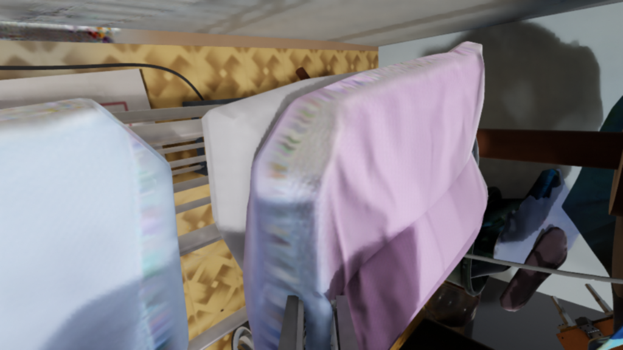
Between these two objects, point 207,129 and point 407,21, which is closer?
point 207,129

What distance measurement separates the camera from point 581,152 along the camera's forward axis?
56.1 centimetres

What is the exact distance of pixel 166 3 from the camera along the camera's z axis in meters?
0.520

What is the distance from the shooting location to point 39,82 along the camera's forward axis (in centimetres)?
57.0

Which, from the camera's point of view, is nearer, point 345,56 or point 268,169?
point 268,169

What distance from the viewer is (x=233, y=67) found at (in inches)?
34.61

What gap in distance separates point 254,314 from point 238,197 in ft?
0.209

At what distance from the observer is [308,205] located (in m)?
0.128

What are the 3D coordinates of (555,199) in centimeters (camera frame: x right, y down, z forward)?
(80.4, 8.1, 98.7)

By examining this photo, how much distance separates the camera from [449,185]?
8.37 inches

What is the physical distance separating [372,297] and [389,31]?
1.075m

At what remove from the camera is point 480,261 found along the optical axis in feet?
3.216

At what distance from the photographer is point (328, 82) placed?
21.0 centimetres

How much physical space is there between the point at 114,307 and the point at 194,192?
760 mm

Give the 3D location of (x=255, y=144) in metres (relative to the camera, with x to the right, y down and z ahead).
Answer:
(-0.031, -0.017, 0.167)

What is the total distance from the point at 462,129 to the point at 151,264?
0.679 ft

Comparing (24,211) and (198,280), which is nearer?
(24,211)
